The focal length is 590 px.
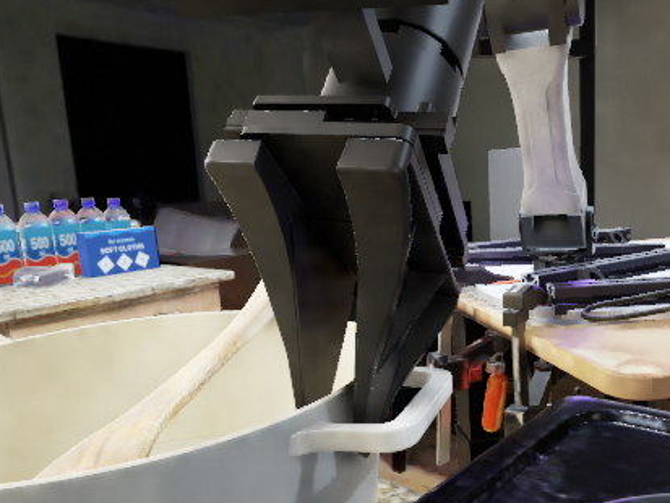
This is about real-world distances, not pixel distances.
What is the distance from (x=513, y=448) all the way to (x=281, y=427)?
0.421ft

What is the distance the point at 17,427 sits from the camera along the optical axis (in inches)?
14.39

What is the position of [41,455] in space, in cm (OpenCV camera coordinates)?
(-17.7, 12.6, 37.4)

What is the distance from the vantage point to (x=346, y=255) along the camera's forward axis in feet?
0.850

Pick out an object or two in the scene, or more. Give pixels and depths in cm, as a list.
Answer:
- water bottle (30, 236): 152.1 cm

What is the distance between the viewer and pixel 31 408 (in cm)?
37.3

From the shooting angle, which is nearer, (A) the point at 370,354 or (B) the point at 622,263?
(A) the point at 370,354

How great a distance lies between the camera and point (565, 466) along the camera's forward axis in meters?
0.258

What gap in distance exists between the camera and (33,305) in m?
1.189

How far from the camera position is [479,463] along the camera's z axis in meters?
0.260

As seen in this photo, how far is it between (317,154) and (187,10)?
0.201 feet

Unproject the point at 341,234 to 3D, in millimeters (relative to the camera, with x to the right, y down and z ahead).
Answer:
(4, -6, 243)

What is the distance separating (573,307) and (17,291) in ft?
4.246

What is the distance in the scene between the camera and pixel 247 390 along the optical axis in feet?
1.327

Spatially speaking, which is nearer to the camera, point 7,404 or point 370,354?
point 370,354

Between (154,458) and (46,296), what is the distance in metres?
1.246

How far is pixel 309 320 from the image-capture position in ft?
0.752
